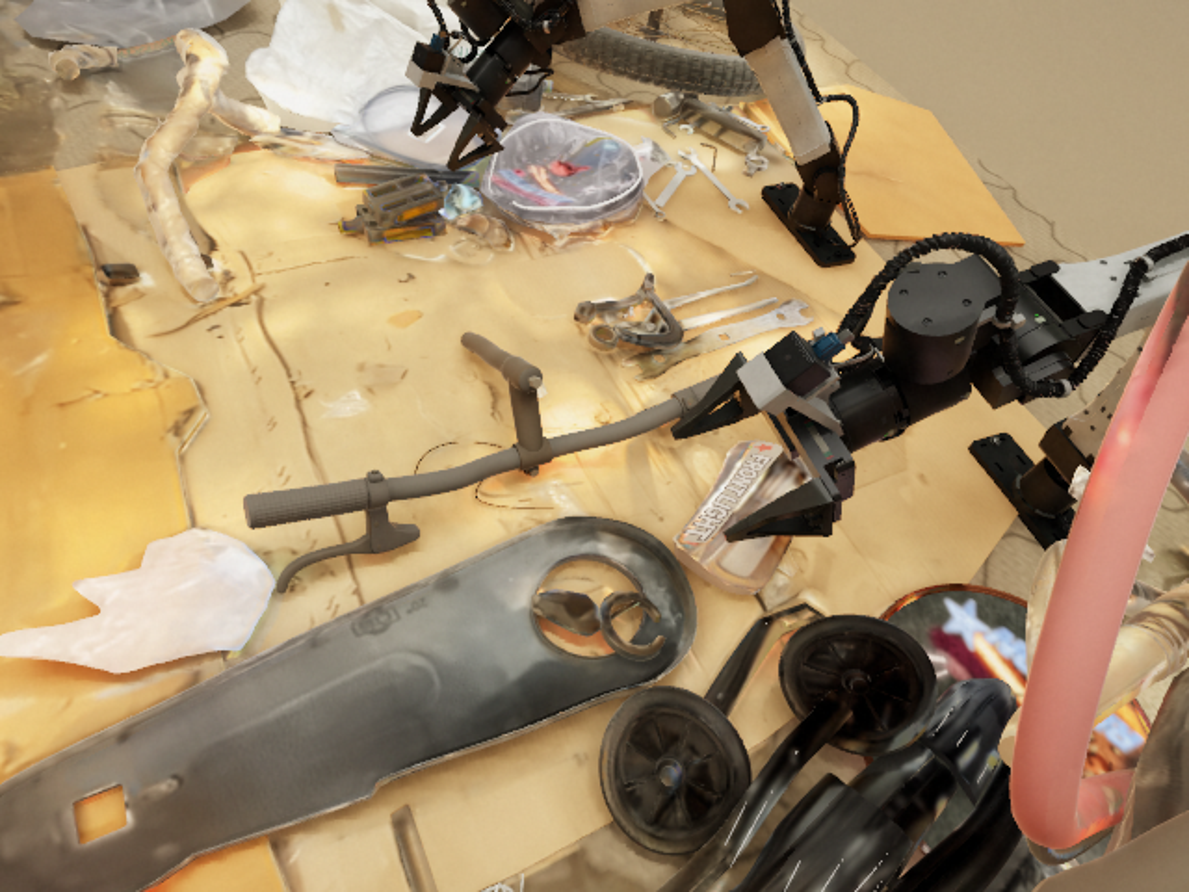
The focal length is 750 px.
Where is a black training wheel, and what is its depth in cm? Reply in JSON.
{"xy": [697, 772], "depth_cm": 65.2}
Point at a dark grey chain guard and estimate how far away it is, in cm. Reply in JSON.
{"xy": [480, 638], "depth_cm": 72.8}
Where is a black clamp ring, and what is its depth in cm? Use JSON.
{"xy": [576, 612], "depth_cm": 73.9}
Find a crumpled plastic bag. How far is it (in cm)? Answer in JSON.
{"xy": [149, 612], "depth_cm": 66.7}
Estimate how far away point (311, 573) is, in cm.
75.7
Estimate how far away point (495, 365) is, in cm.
85.1
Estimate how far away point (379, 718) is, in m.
0.67
